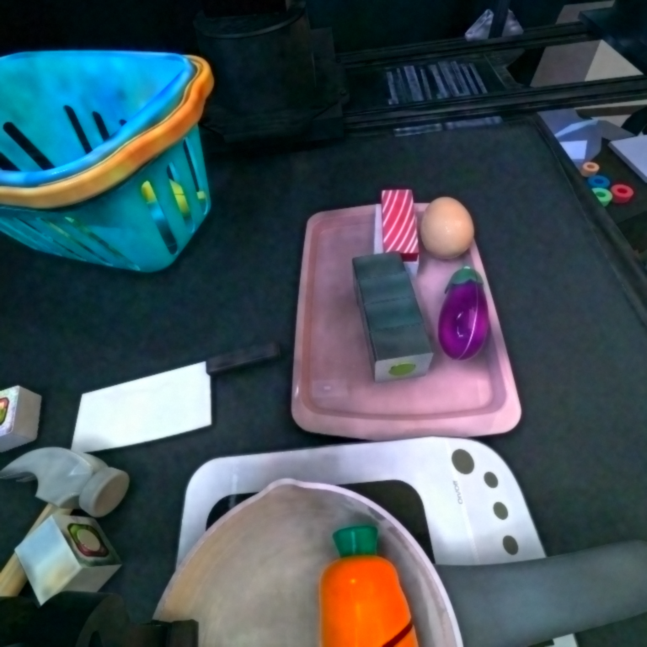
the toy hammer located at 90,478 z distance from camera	210 mm
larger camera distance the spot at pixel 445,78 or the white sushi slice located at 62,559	the spot at pixel 445,78
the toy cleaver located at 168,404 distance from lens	253 mm
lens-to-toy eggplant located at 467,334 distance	229 mm
